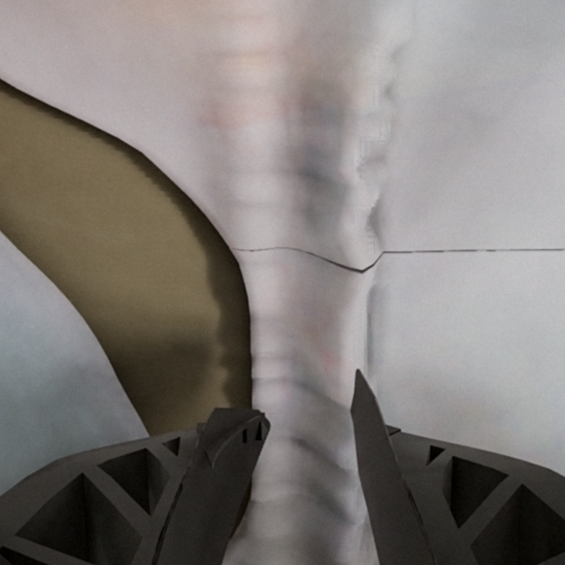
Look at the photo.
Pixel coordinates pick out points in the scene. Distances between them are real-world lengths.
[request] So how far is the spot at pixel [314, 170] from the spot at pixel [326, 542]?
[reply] ~8.3 centimetres
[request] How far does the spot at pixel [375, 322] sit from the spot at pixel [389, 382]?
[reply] ~1.4 centimetres
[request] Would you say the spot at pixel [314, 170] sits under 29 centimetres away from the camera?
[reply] Yep
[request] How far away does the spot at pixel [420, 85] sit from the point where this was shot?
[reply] ~14.3 centimetres
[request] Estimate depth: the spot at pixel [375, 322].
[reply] ~16.4 centimetres
